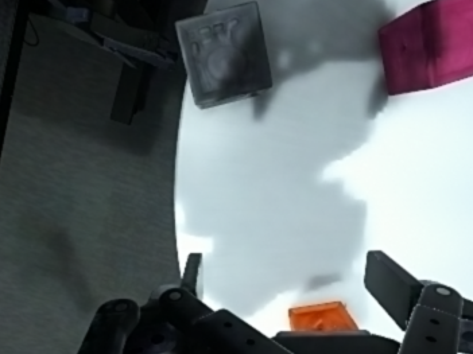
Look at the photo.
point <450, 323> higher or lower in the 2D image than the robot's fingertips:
lower
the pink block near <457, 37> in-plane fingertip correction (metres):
right: 0.123; up: 0.128
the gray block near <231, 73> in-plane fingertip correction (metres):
left: 0.026; up: 0.105
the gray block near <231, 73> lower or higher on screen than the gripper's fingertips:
higher
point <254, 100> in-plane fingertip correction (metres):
left: 0.004; up: 0.091
